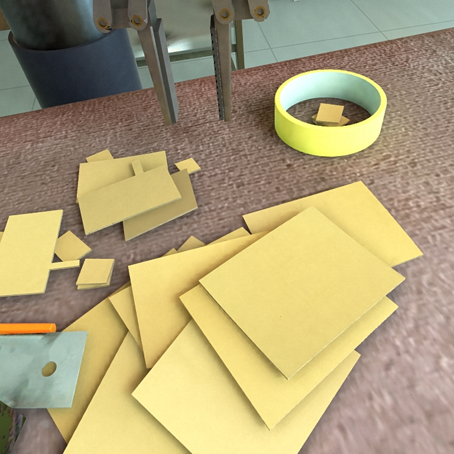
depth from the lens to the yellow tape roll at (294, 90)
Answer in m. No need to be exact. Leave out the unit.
0.35
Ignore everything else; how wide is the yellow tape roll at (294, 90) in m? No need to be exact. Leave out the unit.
0.08
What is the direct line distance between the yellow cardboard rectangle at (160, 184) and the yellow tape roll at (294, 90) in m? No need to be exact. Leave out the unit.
0.14
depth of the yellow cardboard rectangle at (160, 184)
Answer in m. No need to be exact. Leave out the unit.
0.29
